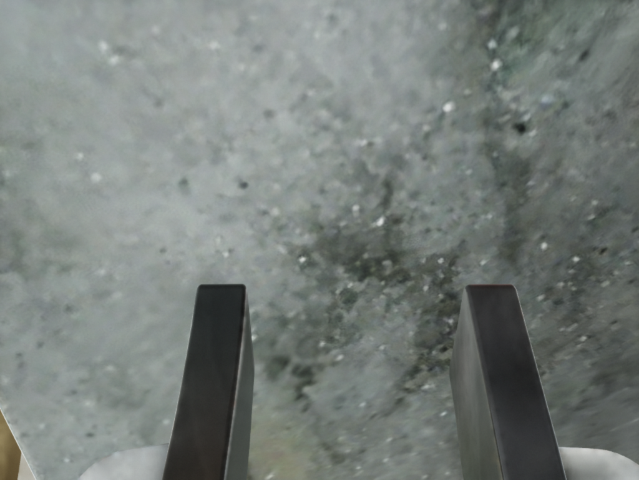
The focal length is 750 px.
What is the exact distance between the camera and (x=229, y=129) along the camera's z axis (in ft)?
0.78

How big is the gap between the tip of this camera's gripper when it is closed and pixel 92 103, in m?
0.14

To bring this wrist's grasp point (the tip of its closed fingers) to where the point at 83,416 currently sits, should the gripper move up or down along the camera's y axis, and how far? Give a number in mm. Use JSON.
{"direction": "down", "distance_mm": 60}

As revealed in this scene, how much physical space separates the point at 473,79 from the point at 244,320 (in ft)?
0.54

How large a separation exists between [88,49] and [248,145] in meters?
0.06

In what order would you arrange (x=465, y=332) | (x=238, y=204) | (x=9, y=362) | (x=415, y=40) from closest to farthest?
(x=465, y=332) < (x=415, y=40) < (x=238, y=204) < (x=9, y=362)

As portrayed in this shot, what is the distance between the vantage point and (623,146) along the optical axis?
271 millimetres

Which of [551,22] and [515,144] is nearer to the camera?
[551,22]

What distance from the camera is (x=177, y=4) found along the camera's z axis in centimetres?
20.9

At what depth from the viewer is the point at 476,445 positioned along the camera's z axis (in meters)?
0.10

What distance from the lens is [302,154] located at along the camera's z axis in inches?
9.78

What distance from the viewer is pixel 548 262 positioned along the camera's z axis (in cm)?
30.3

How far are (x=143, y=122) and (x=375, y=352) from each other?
0.477 feet

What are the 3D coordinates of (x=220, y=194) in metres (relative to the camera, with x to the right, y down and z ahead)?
(-0.033, -0.016, 0.252)

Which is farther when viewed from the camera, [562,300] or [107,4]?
[562,300]

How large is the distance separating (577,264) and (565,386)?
3.23 inches

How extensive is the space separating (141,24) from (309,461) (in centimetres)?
23.0

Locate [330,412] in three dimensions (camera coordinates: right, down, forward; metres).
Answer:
(0.005, 0.078, 0.340)

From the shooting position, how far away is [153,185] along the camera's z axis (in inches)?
9.66

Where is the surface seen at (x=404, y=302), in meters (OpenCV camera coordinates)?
(0.034, 0.025, 0.303)

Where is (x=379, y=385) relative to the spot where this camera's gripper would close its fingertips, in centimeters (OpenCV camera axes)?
(2.2, 5.2, 21.7)

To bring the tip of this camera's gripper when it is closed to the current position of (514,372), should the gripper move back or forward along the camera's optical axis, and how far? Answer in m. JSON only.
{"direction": "back", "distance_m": 0.021}

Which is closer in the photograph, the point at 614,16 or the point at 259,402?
the point at 614,16

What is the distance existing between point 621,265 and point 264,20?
0.19 metres

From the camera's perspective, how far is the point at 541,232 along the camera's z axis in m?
0.29

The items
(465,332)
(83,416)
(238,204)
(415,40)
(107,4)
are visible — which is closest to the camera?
(465,332)

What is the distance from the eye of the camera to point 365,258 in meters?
0.28
